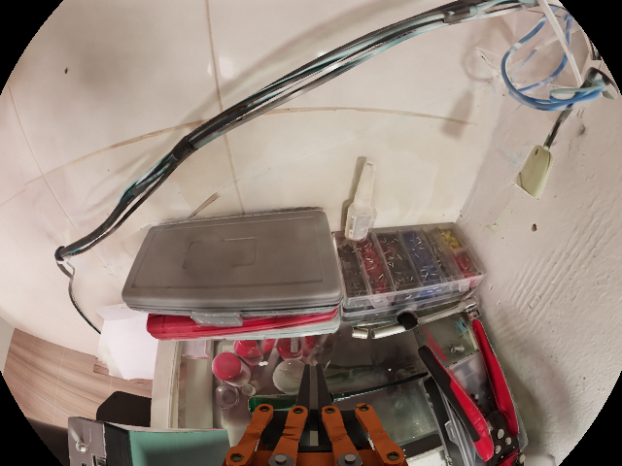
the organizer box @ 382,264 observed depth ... 0.274 m
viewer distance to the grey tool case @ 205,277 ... 0.206 m
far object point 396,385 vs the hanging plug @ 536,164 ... Point 396,385
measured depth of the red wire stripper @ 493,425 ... 0.121 m
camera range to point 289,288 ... 0.198 m
